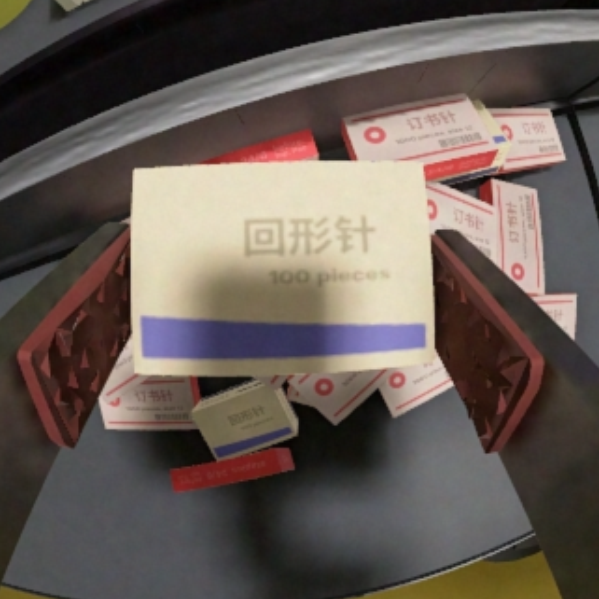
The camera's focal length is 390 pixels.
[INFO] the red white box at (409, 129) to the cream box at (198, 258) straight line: 14.2 cm.
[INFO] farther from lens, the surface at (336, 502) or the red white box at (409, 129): The surface at (336, 502).
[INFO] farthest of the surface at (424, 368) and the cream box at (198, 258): The surface at (424, 368).
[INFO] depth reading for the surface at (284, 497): 25.3 cm.
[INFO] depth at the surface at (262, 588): 26.5 cm.
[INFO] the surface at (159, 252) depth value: 6.2 cm.
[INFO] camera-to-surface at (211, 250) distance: 6.3 cm.
